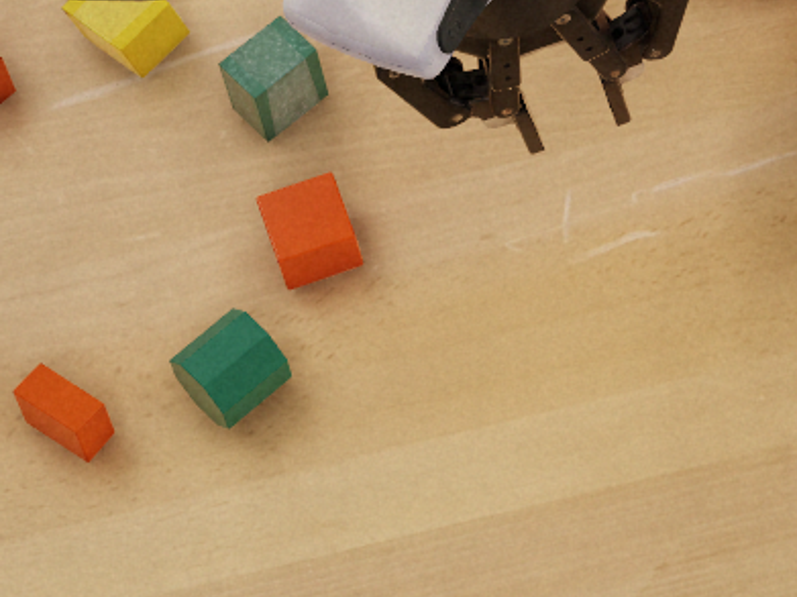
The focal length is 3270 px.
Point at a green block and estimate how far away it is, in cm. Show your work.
Pixel: (213, 363)
Edge pixels: (202, 332), (260, 403)
Apparent size = √((260 - 202)² + (403 - 332)²) = 92 px
True size ≈ 4.0 cm
Distance = focal length · true size / apparent size = 3270 · 4.0 / 92 = 142.2 cm
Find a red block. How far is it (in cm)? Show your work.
Pixel: (329, 251)
Edge pixels: (294, 183), (326, 279)
Apparent size = √((326 - 294)² + (279 - 183)²) = 101 px
True size ≈ 4.5 cm
Distance = focal length · true size / apparent size = 3270 · 4.5 / 101 = 145.7 cm
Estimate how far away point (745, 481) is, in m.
1.403
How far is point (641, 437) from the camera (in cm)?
141.5
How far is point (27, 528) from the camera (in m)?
1.409
